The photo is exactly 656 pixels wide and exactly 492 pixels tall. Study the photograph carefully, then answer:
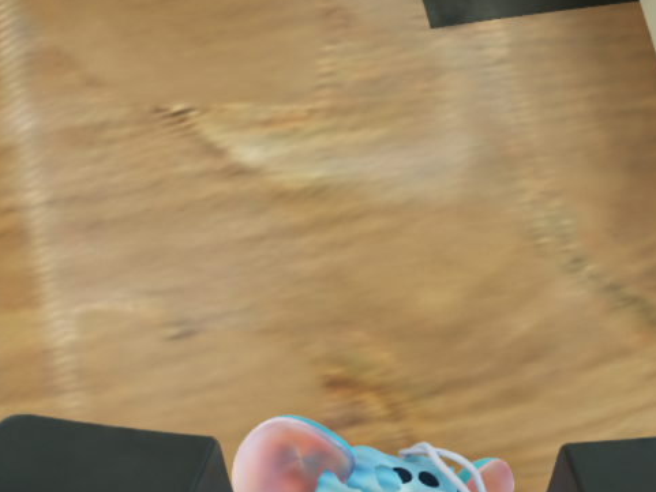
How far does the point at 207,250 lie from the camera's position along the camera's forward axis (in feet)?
0.683

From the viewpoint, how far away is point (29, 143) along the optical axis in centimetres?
21.4

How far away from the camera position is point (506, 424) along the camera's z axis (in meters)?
0.199

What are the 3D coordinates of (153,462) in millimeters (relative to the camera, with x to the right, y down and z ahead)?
(-13, 16, 49)

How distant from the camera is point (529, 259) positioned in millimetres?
203

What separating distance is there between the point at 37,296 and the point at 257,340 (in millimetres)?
71

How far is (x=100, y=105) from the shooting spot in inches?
8.42

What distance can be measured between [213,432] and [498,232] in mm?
103

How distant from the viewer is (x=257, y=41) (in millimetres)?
213

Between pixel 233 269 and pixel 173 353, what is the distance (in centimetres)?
3.1

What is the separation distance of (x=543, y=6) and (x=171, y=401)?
6.66 inches

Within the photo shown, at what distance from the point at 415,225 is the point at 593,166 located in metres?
0.058

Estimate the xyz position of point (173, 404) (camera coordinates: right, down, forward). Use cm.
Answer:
(-4.6, 4.8, 20.5)

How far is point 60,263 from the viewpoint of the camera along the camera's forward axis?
210 mm

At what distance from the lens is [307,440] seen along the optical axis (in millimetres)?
147

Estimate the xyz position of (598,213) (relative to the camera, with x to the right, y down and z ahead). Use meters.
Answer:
(0.082, -0.009, 0.203)

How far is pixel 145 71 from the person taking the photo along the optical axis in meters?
0.214
